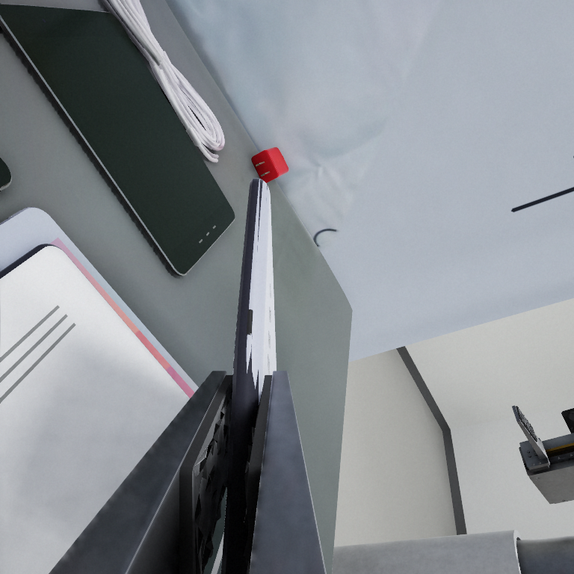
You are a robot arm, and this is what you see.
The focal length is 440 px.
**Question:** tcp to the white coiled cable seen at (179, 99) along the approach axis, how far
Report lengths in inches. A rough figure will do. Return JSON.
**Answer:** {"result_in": 13}

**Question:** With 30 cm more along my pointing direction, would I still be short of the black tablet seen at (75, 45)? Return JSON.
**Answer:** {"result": false}

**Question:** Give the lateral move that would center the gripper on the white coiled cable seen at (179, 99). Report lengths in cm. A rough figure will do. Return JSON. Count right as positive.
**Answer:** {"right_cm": -9}

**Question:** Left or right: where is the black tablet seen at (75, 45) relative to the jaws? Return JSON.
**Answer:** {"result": "left"}

